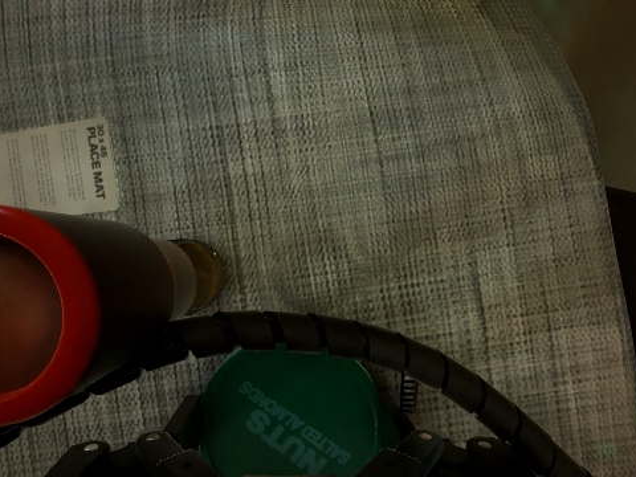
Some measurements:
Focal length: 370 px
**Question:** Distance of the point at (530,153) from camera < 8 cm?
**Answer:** no

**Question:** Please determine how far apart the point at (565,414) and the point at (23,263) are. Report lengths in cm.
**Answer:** approx. 22 cm

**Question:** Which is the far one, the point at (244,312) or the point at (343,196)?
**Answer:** the point at (343,196)

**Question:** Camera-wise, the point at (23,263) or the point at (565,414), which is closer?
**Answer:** the point at (23,263)

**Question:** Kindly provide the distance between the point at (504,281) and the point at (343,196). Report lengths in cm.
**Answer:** approx. 9 cm

